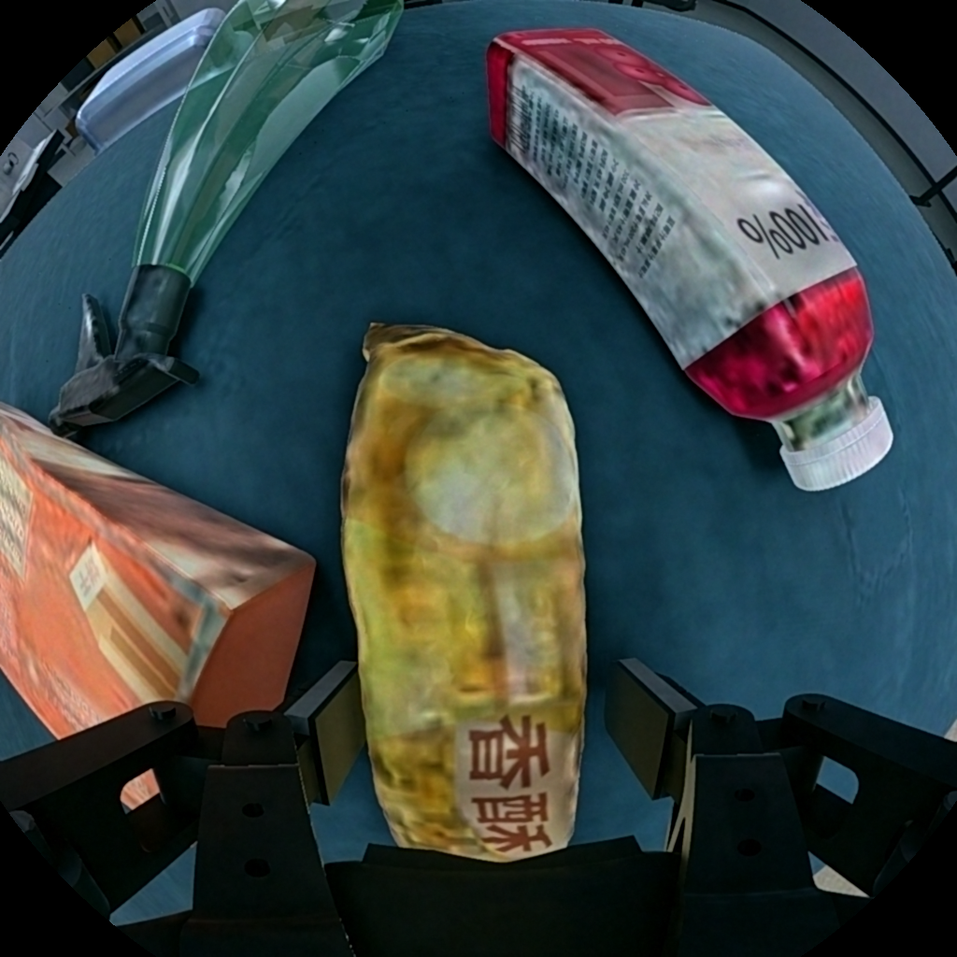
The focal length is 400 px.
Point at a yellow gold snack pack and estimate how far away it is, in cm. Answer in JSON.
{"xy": [446, 626], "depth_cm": 7.7}
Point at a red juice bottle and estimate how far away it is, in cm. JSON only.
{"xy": [760, 257], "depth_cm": 6.4}
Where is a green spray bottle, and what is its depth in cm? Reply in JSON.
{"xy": [247, 117], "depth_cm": 8.8}
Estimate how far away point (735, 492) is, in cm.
11.4
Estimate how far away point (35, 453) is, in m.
0.067
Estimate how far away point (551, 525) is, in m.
0.081
